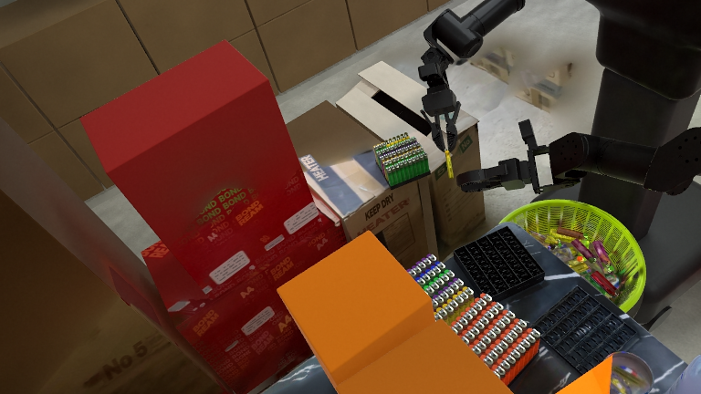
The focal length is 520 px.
* **the yellow-green plastic basket seen at [535, 205] depth from viewpoint:** 1.39 m.
* **distance camera to the surface at [233, 6]:** 2.36 m.
* **Euclidean the surface at [247, 290]–the yellow-green plastic basket seen at [535, 205]:** 0.81 m.
* **the surface at [247, 290] vs the empty black tray seen at [493, 233] nearer camera:** The empty black tray seen at [493, 233].
* **depth reading for the surface at [144, 387]:** 1.39 m.
* **shallower of the surface at [340, 337] and the surface at [443, 180]:** The surface at [340, 337].
